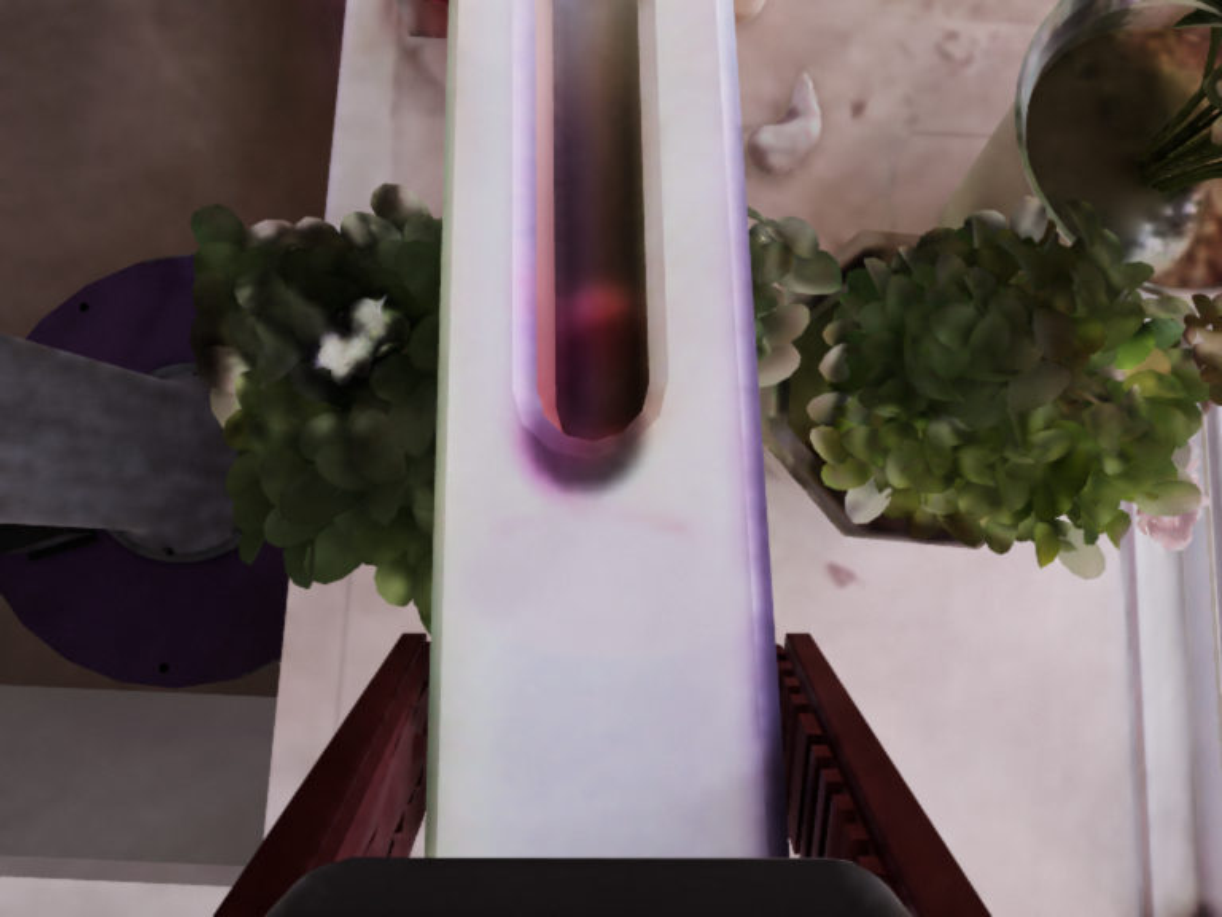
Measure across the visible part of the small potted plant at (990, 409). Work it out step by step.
Actual size: about 19.4 cm
Edge pixels: (966, 547), (1029, 196)
Apparent size = sqrt((1029 - 966)^2 + (547 - 196)^2) = 357 px
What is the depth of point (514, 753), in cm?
8.9
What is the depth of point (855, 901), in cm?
2.2
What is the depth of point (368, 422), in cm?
25.1
